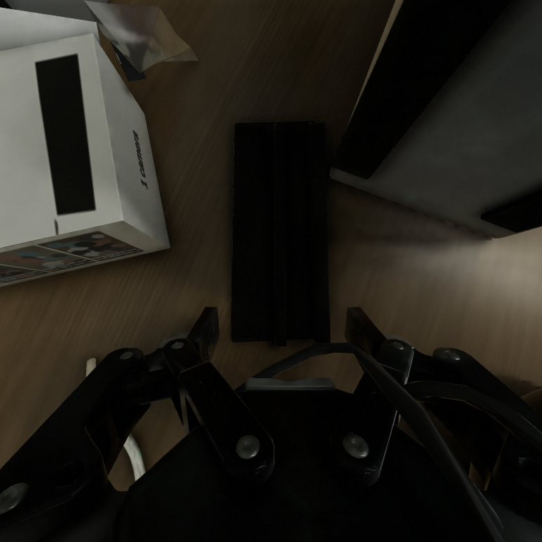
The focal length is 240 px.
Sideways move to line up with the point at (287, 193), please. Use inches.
I need to move sideways to line up with the point at (287, 193), and the move is 0.2 in right.
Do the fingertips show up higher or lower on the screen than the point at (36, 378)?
In the picture, the fingertips appear higher than the point at (36, 378).
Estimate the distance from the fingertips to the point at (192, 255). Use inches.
Measured from the fingertips, the point at (192, 255) is 3.0 in away.
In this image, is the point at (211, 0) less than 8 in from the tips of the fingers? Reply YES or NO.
NO
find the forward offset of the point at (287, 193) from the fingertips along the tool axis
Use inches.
In the pointing direction, the distance still to close between the jaws and the point at (287, 193) is 1.6 in.
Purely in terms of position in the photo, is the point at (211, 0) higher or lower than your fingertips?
The point at (211, 0) is higher in the photo.
